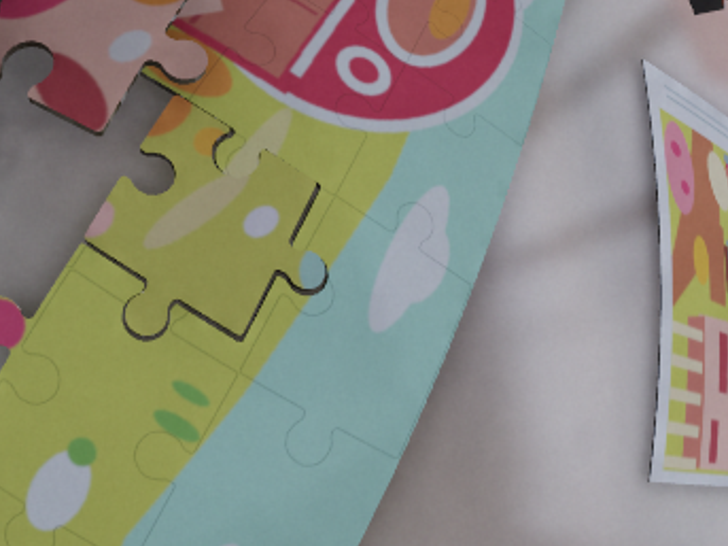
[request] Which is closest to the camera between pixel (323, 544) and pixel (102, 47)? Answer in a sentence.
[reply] Looking at pixel (323, 544) and pixel (102, 47), the camera sits closer to pixel (102, 47).
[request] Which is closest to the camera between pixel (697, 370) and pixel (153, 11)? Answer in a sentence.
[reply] Looking at pixel (697, 370) and pixel (153, 11), the camera sits closer to pixel (153, 11).
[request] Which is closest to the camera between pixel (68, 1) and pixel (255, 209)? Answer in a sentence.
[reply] Looking at pixel (68, 1) and pixel (255, 209), the camera sits closer to pixel (68, 1).
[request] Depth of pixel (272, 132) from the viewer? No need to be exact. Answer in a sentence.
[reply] The camera is separated from pixel (272, 132) by 15 centimeters.
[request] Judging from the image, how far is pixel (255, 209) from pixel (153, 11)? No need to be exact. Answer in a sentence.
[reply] A straight line from pixel (255, 209) to pixel (153, 11) would be 6 centimeters long.
